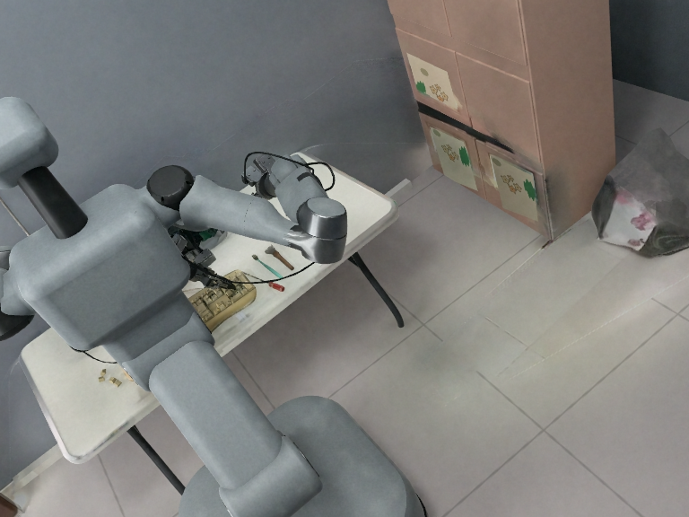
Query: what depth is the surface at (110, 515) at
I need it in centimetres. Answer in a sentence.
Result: The estimated depth of the surface at (110, 515) from the camera is 235cm.
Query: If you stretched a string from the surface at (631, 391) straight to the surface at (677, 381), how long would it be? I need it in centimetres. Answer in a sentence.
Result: In the real scene, the surface at (631, 391) and the surface at (677, 381) are separated by 14cm, point to point.
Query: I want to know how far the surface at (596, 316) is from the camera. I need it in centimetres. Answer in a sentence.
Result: The surface at (596, 316) sits 229cm from the camera.
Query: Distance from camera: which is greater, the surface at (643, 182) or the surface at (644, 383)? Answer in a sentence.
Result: For the surface at (643, 182) versus the surface at (644, 383), the deeper object is the surface at (643, 182).
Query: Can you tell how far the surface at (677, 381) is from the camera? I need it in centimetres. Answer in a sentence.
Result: In camera coordinates, the surface at (677, 381) has a depth of 204cm.
